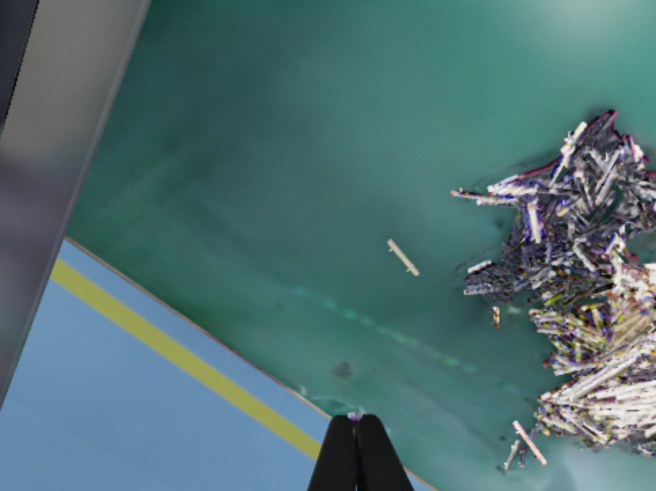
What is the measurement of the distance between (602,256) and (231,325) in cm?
17.3

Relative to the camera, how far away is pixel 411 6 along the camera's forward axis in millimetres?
302

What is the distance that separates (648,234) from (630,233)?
0.034 ft

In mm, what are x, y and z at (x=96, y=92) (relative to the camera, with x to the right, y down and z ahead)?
(-45, -29, 161)

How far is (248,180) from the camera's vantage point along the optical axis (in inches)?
13.52

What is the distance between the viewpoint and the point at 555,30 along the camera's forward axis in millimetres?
310

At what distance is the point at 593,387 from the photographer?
41.8 cm

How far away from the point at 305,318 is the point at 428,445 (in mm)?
119

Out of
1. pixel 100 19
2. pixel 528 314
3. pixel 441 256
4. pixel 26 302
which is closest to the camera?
pixel 100 19

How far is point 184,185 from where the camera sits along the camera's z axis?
0.344 meters

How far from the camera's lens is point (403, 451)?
45.6 centimetres

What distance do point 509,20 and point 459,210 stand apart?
84 millimetres

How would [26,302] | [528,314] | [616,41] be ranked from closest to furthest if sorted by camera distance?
1. [26,302]
2. [616,41]
3. [528,314]

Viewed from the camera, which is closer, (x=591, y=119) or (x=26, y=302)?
(x=26, y=302)

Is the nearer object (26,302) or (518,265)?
(26,302)

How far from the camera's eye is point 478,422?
0.444m

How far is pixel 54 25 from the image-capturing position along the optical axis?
0.500 feet

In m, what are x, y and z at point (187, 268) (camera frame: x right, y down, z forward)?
(-0.063, 0.010, 0.370)

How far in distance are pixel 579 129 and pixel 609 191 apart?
3.8cm

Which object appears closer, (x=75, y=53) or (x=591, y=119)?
(x=75, y=53)

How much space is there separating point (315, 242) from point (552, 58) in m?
0.123

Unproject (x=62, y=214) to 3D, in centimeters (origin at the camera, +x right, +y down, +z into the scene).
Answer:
(-5.7, -0.7, 17.8)

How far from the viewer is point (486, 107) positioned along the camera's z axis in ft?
1.075
